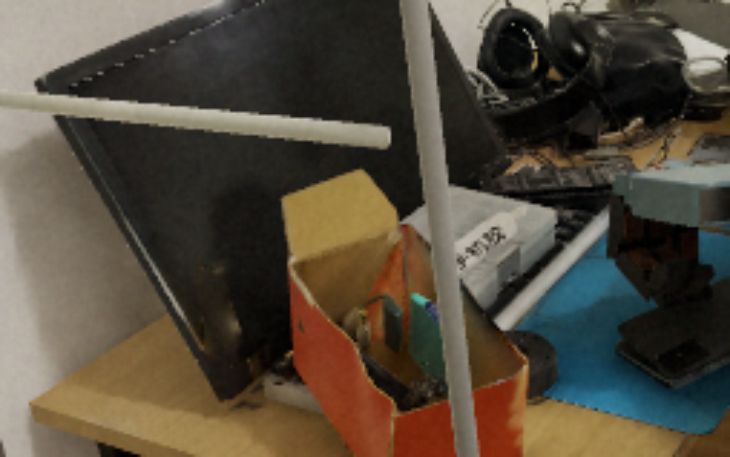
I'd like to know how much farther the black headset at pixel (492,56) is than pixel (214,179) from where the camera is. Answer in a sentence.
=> The distance from the camera to the black headset at pixel (492,56) minus the distance to pixel (214,179) comes out to 42.4cm.
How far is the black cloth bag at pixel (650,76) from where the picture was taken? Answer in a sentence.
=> As far as I can tell, the black cloth bag at pixel (650,76) is 130.7cm from the camera.
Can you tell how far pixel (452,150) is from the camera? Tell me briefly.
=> The distance between the lens and pixel (452,150) is 117.1cm.
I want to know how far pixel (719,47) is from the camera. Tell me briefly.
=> Looking through the camera, pixel (719,47) is about 143.2cm away.
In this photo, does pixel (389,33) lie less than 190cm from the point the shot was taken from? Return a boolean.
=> True
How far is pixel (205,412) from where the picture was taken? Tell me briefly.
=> The distance between the lens and pixel (205,412) is 93.1cm.
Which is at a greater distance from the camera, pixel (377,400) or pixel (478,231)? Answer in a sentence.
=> Measured from the camera, the farther of pixel (377,400) and pixel (478,231) is pixel (478,231).
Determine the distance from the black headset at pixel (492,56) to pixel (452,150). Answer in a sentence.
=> Taking depth into account, the black headset at pixel (492,56) and pixel (452,150) are 25.1cm apart.
